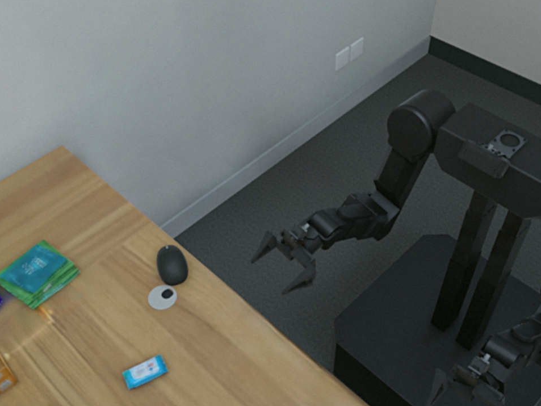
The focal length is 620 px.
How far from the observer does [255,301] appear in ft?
7.76

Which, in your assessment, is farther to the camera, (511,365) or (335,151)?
(335,151)

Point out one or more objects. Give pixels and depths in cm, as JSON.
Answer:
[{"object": "light blue packet", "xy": [146, 372], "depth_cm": 135.3}, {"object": "green sachet", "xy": [28, 297], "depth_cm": 148.0}, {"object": "teal sachet", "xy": [34, 262], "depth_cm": 153.9}, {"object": "black computer mouse", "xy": [171, 270], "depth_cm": 150.8}, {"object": "grey cable hole cover", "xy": [152, 301], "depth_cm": 149.3}]

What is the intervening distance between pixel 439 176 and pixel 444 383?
5.567 ft

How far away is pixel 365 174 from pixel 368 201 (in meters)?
1.20

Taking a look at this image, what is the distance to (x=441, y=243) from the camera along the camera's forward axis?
220.0 centimetres

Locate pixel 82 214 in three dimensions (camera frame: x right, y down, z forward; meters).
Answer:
(-0.510, 0.031, 1.687)

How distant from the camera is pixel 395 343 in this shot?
6.390ft

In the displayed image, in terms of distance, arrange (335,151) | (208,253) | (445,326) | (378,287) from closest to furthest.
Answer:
(445,326), (378,287), (208,253), (335,151)

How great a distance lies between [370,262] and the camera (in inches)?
97.21

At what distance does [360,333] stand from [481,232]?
0.55m

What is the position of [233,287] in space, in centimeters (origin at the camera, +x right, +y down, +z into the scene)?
(-14.5, 32.6, 241.3)

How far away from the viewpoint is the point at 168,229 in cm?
252.3

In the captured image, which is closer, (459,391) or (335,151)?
(459,391)

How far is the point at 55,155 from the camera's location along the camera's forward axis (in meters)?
1.84

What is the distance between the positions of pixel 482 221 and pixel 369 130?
1.47 m

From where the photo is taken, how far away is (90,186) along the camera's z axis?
1.75 meters

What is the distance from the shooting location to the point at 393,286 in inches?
82.23
